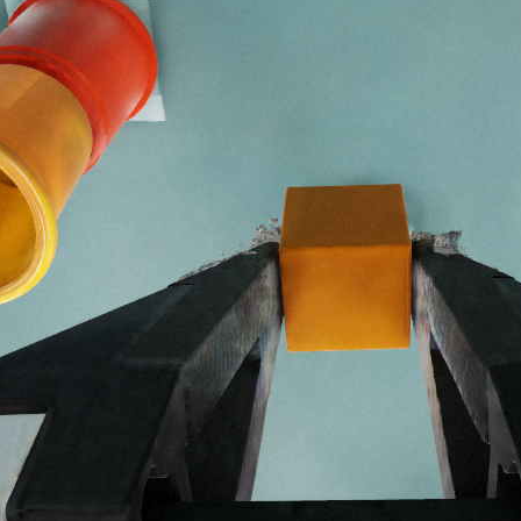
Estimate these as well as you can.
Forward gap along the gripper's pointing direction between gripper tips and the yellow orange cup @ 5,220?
Close to 88 mm.
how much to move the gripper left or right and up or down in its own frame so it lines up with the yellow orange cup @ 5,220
To center the yellow orange cup @ 5,220 on the tool axis, the gripper moves 113 mm to the left and 42 mm down.
